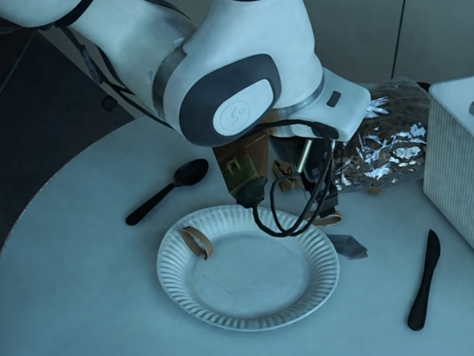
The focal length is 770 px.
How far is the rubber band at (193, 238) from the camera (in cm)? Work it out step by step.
Physical size ≈ 4.7 cm
Edges: (183, 228), (210, 255)
Apparent size = √((210 − 183)² + (255 − 228)²) = 38 px
Depth = focal length × physical size ÷ apparent size = 770 × 4.7 ÷ 38 = 95.2 cm
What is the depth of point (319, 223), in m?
1.037
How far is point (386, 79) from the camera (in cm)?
184.1
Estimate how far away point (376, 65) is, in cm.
184.6
